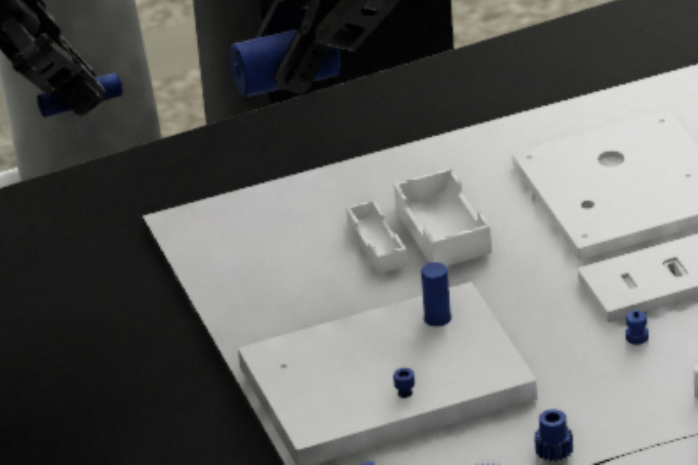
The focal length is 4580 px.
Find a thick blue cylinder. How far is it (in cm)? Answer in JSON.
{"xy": [249, 80], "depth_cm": 273.7}
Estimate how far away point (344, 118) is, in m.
2.921
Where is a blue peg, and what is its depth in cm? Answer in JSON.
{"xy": [438, 312], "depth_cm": 270.4}
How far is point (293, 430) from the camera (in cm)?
263.5
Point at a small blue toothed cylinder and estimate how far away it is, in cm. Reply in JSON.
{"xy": [557, 446], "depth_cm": 262.0}
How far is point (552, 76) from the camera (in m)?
2.950
